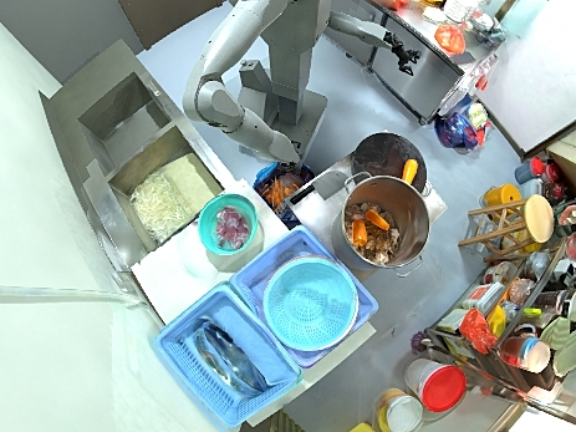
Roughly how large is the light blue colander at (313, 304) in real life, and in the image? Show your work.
Physical size ≈ 31.9 cm
Opposite edges: (264, 304), (358, 304)
Size in the image = 358 - 264 = 94 px
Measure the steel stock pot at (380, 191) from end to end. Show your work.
Physical size ≈ 33.0 cm
Opposite edges: (371, 269), (394, 176)
Size in the image = √((394 - 371)² + (269 - 176)²) = 96 px
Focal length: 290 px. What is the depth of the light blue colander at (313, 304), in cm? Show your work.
Distance = focal length · physical size / size in the image = 290 · 31.9 / 94 = 98.4 cm
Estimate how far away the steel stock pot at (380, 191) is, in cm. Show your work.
Distance = focal length · physical size / size in the image = 290 · 33.0 / 96 = 99.7 cm
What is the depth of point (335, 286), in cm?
103.1
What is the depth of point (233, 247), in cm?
107.9
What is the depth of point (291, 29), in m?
1.004
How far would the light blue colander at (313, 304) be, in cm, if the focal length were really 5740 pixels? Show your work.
Distance = focal length · physical size / size in the image = 5740 · 31.9 / 94 = 1947.9 cm
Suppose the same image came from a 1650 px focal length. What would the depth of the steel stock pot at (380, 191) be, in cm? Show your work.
Distance = focal length · physical size / size in the image = 1650 · 33.0 / 96 = 567.2 cm
